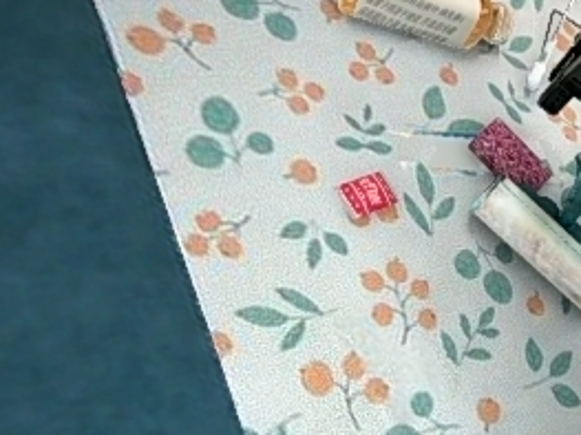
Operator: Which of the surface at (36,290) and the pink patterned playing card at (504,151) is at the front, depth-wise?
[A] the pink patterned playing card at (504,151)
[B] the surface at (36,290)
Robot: [B]
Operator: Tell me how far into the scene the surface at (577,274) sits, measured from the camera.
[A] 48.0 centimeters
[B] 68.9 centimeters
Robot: [A]
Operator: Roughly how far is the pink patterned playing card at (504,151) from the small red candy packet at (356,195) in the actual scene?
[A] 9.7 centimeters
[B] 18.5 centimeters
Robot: [B]
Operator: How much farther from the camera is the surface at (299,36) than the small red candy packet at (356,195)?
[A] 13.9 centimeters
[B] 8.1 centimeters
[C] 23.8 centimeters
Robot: [B]
